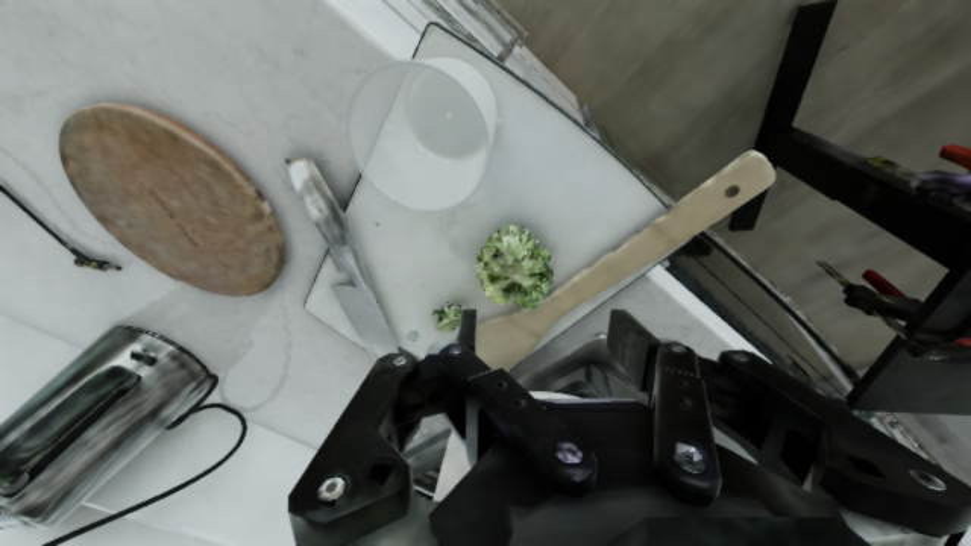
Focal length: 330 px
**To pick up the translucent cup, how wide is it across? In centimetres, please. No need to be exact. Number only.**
7

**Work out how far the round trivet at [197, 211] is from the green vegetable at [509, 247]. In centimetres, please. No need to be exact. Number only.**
27

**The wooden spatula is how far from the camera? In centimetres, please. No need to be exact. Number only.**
21

